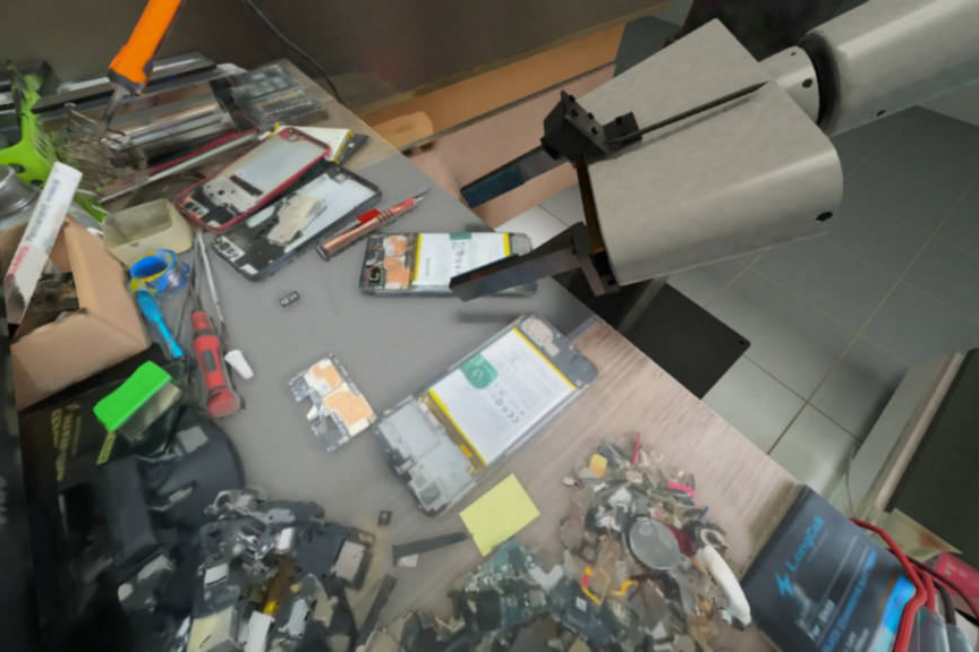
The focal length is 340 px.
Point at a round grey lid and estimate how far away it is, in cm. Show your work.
Position in the image: (641, 543)
Edges: (635, 559), (668, 526)
Span in pixels = √((668 - 635)² + (559 - 526)²) = 47 px
Physical span ≈ 2.7 cm
Distance from the camera = focal length · physical span / span in pixels = 340 · 2.7 / 47 = 19.5 cm
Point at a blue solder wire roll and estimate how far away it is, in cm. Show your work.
Position in the image: (147, 274)
Edges: (143, 254), (177, 288)
Span in pixels = √((177 - 143)² + (288 - 254)²) = 48 px
Physical span ≈ 4.0 cm
Distance from the camera = focal length · physical span / span in pixels = 340 · 4.0 / 48 = 28.3 cm
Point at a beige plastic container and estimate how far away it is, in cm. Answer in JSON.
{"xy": [160, 225], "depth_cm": 32.8}
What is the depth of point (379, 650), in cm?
16.9
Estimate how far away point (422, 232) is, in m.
0.323
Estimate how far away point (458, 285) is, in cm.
23.3
